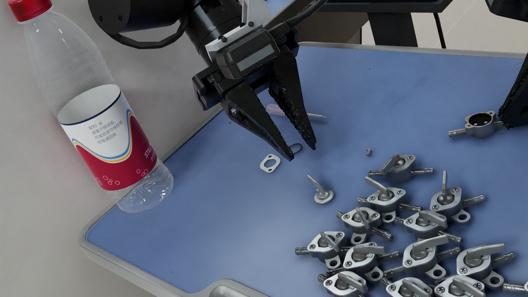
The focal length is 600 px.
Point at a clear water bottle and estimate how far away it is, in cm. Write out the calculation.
Pixel: (93, 102)
Opposite edges: (37, 16), (150, 208)
Apparent span = sqrt((150 - 37)^2 + (208 - 16)^2) = 223 px
Actual span: about 20.8 cm
Depth = focal length * actual span / apparent span = 600 * 20.8 / 223 = 56.0 cm
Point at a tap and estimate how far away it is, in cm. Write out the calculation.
Pixel: (425, 264)
Opposite edges: (416, 241), (426, 276)
Apparent span = sqrt((426 - 416)^2 + (276 - 241)^2) = 36 px
Actual span: about 2.5 cm
Depth = focal length * actual span / apparent span = 600 * 2.5 / 36 = 41.7 cm
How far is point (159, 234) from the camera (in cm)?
55.9
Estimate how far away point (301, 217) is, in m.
0.510
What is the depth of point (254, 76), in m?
0.511
